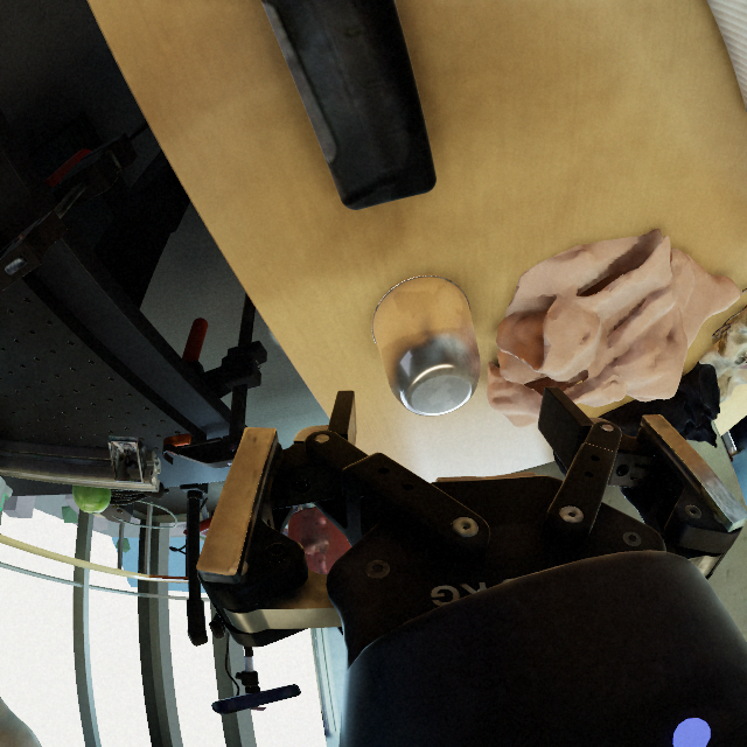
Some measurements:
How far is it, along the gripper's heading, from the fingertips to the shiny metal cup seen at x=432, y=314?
I'd say 5.8 centimeters.

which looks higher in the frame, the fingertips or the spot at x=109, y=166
In the frame, the spot at x=109, y=166 appears higher than the fingertips.

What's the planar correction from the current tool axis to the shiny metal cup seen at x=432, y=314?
The gripper should go 0.1 centimeters left and 2.6 centimeters up.

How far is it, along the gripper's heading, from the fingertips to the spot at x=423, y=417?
I'd say 19.2 centimeters.

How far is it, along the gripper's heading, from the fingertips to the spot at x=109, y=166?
I'd say 4.0 centimeters.

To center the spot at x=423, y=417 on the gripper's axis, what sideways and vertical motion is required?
The alignment correction needed for the spot at x=423, y=417 in the gripper's frame is 1.4 centimeters right and 11.6 centimeters down.

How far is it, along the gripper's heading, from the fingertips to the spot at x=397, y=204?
I'd say 4.7 centimeters.

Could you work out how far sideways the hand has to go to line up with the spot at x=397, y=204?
Probably 2.3 centimeters left.

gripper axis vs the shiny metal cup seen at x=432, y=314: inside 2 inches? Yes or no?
Yes.

